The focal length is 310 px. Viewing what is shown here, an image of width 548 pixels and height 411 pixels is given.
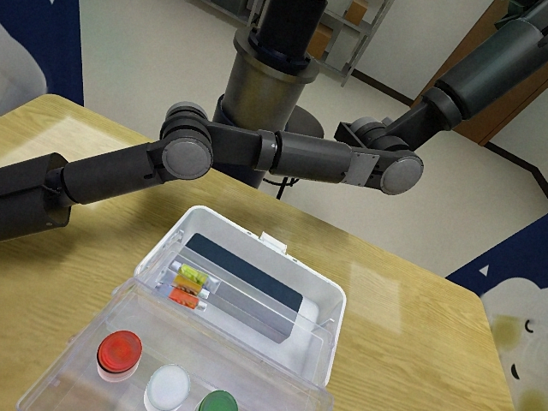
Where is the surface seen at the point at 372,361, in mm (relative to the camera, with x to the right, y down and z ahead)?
(155, 247, 490)

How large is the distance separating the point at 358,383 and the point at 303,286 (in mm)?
159

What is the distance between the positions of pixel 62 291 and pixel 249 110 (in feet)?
1.507

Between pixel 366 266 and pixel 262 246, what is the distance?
0.259 meters

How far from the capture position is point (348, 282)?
0.575 meters

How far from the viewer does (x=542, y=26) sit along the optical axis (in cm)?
43.7

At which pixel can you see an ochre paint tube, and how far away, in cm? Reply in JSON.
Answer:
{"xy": [193, 288], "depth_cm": 36.6}

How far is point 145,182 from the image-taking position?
330mm

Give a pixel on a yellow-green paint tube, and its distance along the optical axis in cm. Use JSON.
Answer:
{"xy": [188, 271], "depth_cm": 37.8}

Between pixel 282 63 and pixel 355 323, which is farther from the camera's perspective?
pixel 282 63

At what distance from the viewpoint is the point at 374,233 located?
1.888 m

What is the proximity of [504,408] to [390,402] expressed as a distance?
0.237m

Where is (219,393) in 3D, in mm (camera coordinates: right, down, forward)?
(-45, 157, 259)

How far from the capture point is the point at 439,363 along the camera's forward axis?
21.16 inches

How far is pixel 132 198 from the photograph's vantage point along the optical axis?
0.514 m

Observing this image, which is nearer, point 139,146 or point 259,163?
point 139,146

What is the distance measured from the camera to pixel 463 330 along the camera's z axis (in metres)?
0.609

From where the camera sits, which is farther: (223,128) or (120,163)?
(223,128)

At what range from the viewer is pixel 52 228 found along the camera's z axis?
32.0cm
